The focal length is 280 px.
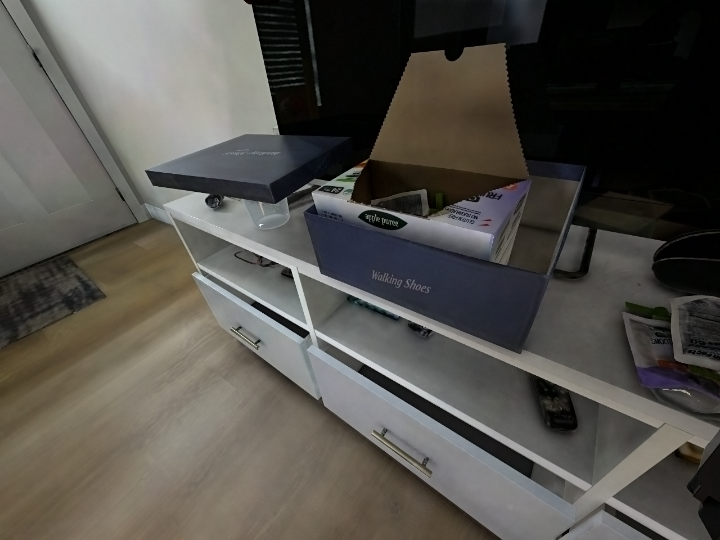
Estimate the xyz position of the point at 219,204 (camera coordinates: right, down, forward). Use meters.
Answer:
(-0.372, -0.173, 0.745)

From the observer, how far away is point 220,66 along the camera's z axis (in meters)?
1.008

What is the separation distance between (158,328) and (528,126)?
1490 millimetres

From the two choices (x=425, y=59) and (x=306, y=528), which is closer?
(x=425, y=59)

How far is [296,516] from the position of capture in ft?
2.246

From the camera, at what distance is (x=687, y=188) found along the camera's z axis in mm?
362

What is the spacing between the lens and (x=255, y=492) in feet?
2.397

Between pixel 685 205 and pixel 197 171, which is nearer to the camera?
pixel 685 205

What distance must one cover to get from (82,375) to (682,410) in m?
1.612

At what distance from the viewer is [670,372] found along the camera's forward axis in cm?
26.1

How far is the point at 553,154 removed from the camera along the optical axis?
0.425m

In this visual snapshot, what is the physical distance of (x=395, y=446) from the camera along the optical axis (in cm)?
57.4

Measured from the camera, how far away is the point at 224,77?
1.026m

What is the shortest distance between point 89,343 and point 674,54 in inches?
72.80

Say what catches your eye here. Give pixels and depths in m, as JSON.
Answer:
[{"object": "dark blue box lid", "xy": [225, 163], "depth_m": 0.527}]

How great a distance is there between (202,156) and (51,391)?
1.147 metres

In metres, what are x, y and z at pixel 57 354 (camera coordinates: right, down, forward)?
(-1.269, 0.352, 1.183)

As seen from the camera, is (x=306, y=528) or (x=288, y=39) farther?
(x=306, y=528)
